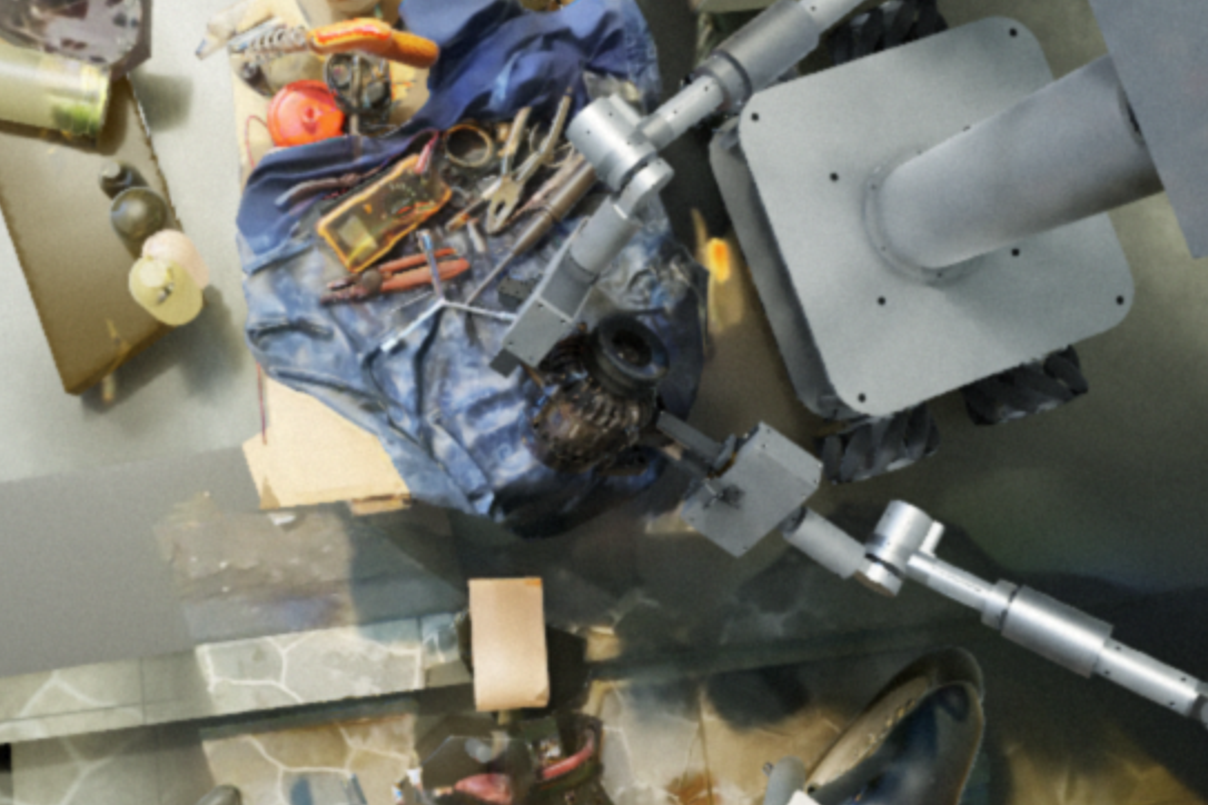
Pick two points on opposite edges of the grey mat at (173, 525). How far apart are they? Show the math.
True span ≈ 28.1 cm
Edge pixels: (164, 458), (192, 648)
Span in pixels = √((192 - 164)² + (648 - 458)²) = 192 px
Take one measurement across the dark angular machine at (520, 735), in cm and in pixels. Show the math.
True span ≈ 30.0 cm
Edge pixels: (411, 754), (602, 722)
Span in pixels = √((602 - 411)² + (754 - 722)²) = 194 px
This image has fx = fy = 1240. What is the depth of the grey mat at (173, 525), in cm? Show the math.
Depth = focal length × true span / span in pixels = 1240 × 28.1 / 192 = 181.5 cm
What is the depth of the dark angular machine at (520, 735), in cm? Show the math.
Depth = focal length × true span / span in pixels = 1240 × 30.0 / 194 = 191.8 cm
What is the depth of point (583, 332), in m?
1.395
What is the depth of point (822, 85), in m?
1.768
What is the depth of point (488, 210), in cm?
150.0
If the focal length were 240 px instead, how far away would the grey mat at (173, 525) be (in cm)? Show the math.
Depth = focal length × true span / span in pixels = 240 × 28.1 / 192 = 35.1 cm
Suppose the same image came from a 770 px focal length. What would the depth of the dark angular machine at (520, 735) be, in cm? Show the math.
Depth = focal length × true span / span in pixels = 770 × 30.0 / 194 = 119.1 cm
